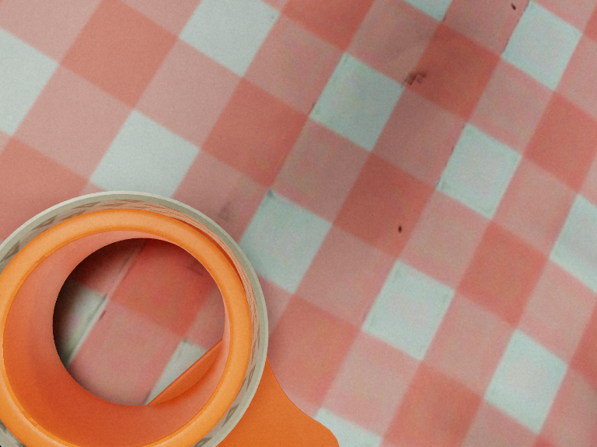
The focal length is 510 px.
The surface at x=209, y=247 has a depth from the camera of 15 cm.
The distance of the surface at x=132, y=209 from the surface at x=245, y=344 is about 5 cm.
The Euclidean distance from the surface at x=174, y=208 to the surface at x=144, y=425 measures 7 cm.
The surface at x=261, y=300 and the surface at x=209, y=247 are 2 cm apart.
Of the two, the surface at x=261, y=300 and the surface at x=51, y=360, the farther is the surface at x=51, y=360.
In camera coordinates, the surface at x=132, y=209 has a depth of 14 cm.
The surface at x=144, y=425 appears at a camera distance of 16 cm.
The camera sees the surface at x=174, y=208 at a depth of 14 cm.
